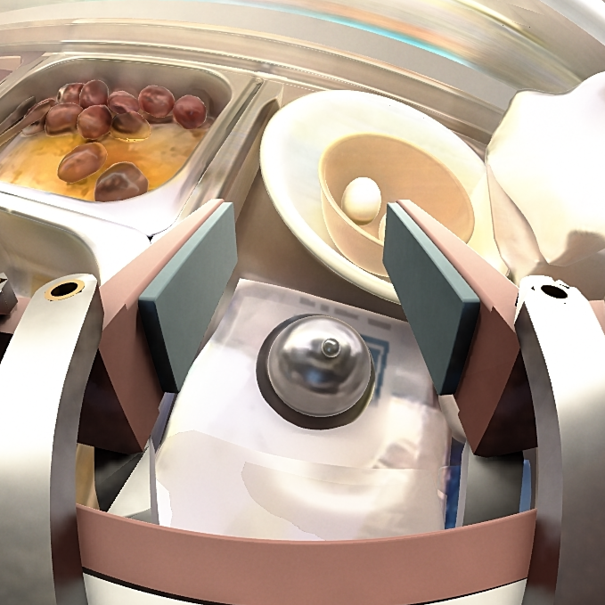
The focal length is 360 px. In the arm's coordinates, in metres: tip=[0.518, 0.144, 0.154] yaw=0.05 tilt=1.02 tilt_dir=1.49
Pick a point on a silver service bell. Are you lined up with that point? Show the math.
Silver service bell: pixel (293, 380)
Spot straight below the gripper: (264, 370)
Gap right in the picture ≈ 0.017 m
Gap up in the picture ≈ -0.010 m
Picture right, in the arm's axes = (cos(yaw), sin(yaw)) = (cos(0.05), sin(0.05)) = (0.999, 0.050)
Picture up, in the arm's axes = (-sin(yaw), cos(yaw)) = (-0.050, 0.999)
Move = gap right × picture right + gap up × picture up = 0.017 × (0.999, 0.050) + (-0.010) × (-0.050, 0.999) = (0.017, -0.009) m
Goal = tip + move = (0.518, 0.144) + (0.017, -0.009) = (0.535, 0.135) m
Length of the move = √(0.017² + (-0.009)²) = 0.019 m
Lined up (within 0.02 m)? 0.019 < 0.02, so yes
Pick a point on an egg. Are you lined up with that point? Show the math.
Egg: pixel (361, 200)
Spot straight below the gripper: (264, 370)
Gap right in the picture ≈ 0.075 m
Gap up in the picture ≈ 0.160 m
Picture right, in the arm's axes = (cos(yaw), sin(yaw)) = (cos(0.05), sin(0.05)) = (0.999, 0.050)
Picture up, in the arm's axes = (-sin(yaw), cos(yaw)) = (-0.050, 0.999)
Move = gap right × picture right + gap up × picture up = 0.075 × (0.999, 0.050) + 0.160 × (-0.050, 0.999) = (0.067, 0.164) m
Goal = tip + move = (0.518, 0.144) + (0.067, 0.164) = (0.585, 0.308) m
Length of the move = √(0.067² + 0.164²) = 0.177 m
Lined up (within 0.02 m)? 0.177 ≥ 0.02, so no
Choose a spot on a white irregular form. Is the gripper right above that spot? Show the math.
White irregular form: pixel (589, 192)
Spot straight below the gripper: (264, 370)
Gap right in the picture ≈ 0.189 m
Gap up in the picture ≈ 0.075 m
Picture right, in the arm's axes = (cos(yaw), sin(yaw)) = (cos(0.05), sin(0.05)) = (0.999, 0.050)
Picture up, in the arm's axes = (-sin(yaw), cos(yaw)) = (-0.050, 0.999)
Move = gap right × picture right + gap up × picture up = 0.189 × (0.999, 0.050) + 0.075 × (-0.050, 0.999) = (0.185, 0.084) m
Goal = tip + move = (0.518, 0.144) + (0.185, 0.084) = (0.703, 0.228) m
Length of the move = √(0.185² + 0.084²) = 0.203 m
Lined up (within 0.02 m)? 0.203 ≥ 0.02, so no
